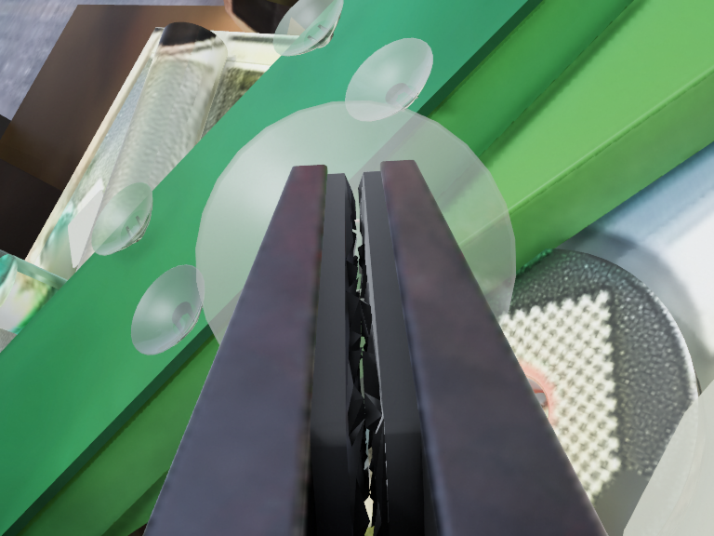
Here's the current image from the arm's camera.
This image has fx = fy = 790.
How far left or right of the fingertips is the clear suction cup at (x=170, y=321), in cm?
8 centimeters to the left
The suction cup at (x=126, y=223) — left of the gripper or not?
Yep
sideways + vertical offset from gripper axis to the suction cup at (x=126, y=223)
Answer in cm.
11 centimeters to the left and 10 centimeters down
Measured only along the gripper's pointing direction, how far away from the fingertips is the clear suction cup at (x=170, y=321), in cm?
23 centimeters
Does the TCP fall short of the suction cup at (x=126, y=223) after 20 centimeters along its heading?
Yep
